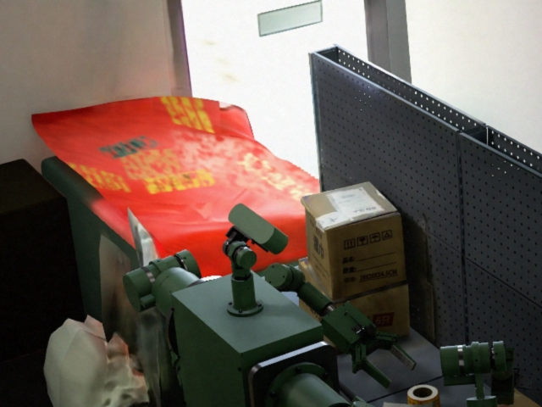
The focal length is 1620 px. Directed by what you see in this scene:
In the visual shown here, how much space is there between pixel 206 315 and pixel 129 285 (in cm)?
39.1

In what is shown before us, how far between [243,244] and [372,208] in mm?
791

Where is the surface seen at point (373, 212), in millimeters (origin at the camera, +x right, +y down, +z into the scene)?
(237, 21, 3762)

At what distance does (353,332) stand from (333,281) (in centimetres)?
17.8

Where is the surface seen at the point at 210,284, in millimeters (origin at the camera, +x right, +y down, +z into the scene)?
(-120, 160, 3208)

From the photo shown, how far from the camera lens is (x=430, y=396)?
3.556 m

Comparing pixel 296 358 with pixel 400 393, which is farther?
pixel 400 393

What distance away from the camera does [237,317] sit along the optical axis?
3073 millimetres

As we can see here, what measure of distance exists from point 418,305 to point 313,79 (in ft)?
2.112

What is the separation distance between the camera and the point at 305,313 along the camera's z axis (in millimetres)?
3064

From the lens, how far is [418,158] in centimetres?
372.1

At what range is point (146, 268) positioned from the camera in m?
3.448

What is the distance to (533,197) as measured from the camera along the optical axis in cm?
331.8

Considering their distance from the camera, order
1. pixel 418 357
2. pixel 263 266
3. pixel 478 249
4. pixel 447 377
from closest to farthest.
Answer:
1. pixel 447 377
2. pixel 478 249
3. pixel 418 357
4. pixel 263 266

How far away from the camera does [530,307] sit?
135.19 inches

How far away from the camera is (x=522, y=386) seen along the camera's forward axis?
123.77 inches

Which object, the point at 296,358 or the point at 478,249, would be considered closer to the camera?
the point at 296,358
